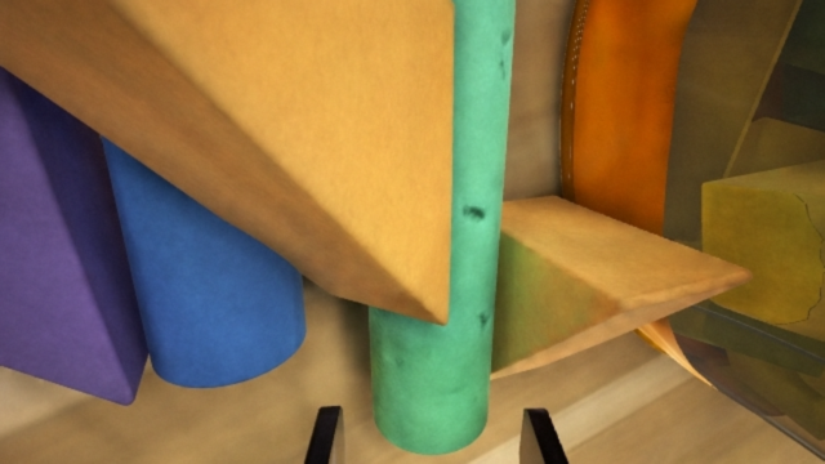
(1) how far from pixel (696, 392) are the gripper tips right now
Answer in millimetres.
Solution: About 175 millimeters.
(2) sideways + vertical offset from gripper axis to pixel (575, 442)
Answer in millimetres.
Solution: About 71 millimeters to the right and 66 millimeters down.
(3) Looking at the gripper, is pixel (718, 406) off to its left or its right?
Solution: right
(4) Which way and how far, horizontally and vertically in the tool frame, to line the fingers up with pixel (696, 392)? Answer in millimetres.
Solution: The sideways and vertical offset from the gripper's axis to pixel (696, 392) is 142 millimeters to the right and 58 millimeters down.
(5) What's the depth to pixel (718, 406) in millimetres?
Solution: The camera is 252 millimeters from pixel (718, 406).
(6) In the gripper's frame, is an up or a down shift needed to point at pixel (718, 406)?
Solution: In the gripper's own frame, pointing straight at pixel (718, 406) requires the gripper to move down.
